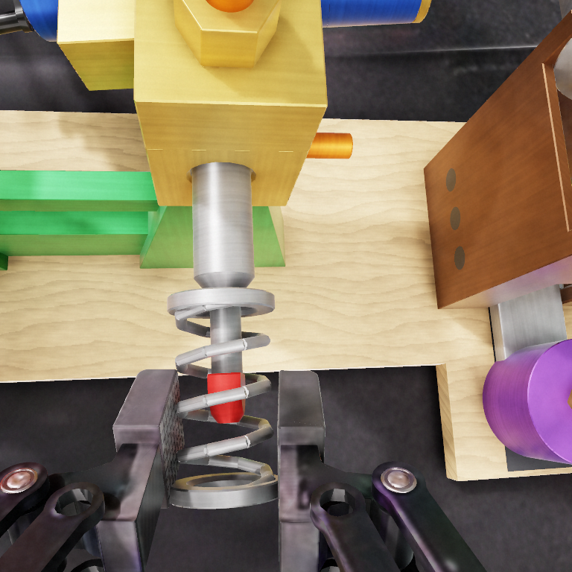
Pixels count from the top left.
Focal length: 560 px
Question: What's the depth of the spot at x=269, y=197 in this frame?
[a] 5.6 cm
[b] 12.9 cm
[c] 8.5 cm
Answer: [b] 12.9 cm

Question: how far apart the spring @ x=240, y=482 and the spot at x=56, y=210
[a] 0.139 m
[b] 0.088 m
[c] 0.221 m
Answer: [b] 0.088 m

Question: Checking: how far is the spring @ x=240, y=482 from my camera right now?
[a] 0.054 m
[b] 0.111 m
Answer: [b] 0.111 m

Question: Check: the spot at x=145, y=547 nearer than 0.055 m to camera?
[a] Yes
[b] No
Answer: [b] No

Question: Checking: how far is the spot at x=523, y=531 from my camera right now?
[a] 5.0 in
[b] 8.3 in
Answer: [b] 8.3 in

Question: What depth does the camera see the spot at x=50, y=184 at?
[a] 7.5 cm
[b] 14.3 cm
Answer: [b] 14.3 cm

